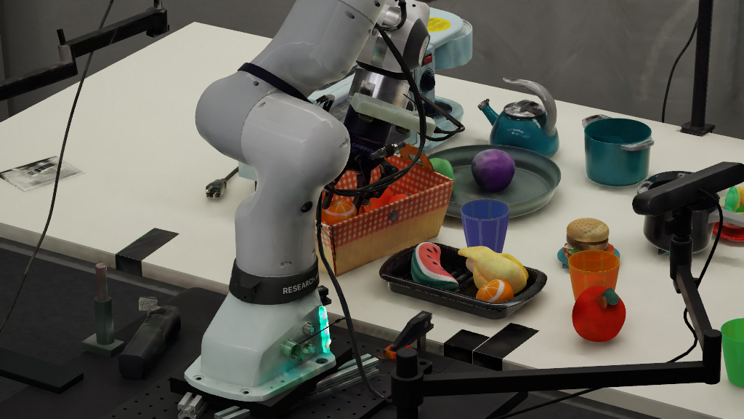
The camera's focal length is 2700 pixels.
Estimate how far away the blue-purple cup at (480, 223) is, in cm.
426.0
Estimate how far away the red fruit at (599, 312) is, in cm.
402.5
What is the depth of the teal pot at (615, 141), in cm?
448.6
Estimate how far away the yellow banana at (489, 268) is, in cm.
415.7
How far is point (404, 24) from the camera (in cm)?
411.9
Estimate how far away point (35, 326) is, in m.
5.81
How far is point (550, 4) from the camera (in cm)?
533.6
